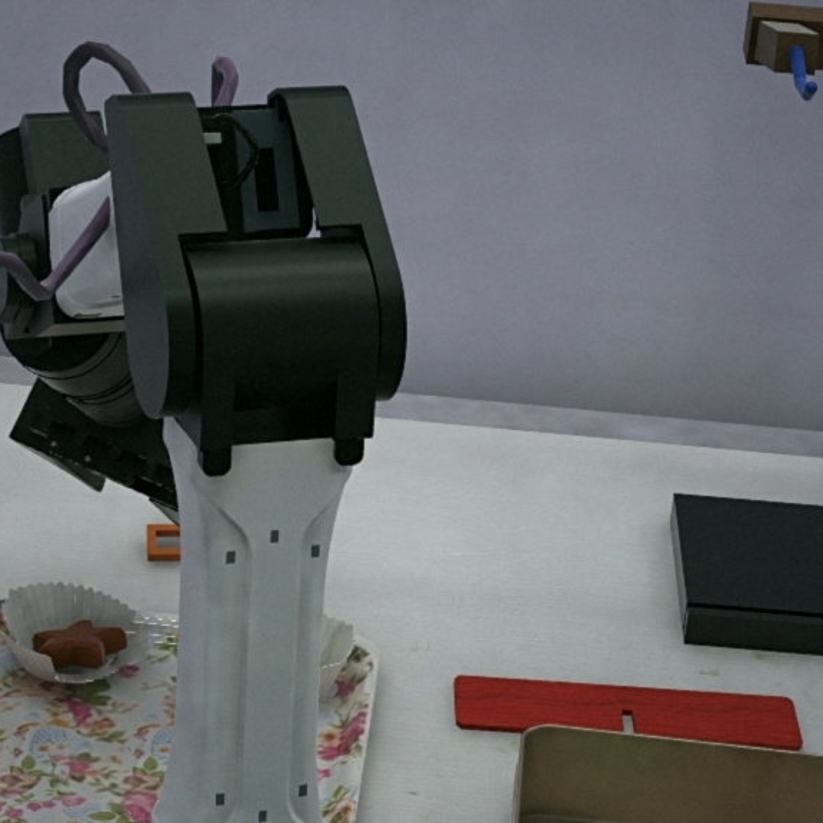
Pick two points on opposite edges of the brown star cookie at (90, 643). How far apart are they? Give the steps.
Real size: about 5.0 cm
Endpoints: (33, 645), (126, 642)
Size in the image = sqrt((126 - 33)^2 + (645 - 642)^2) = 93 px
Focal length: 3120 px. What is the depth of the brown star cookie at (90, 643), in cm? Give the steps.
Distance from the camera = focal length * real size / size in the image = 3120 * 5.0 / 93 = 167.7 cm
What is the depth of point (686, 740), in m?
1.522
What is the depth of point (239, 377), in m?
1.117
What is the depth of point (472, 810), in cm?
155.2
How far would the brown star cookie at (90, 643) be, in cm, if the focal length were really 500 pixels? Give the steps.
Distance from the camera = focal length * real size / size in the image = 500 * 5.0 / 93 = 26.9 cm
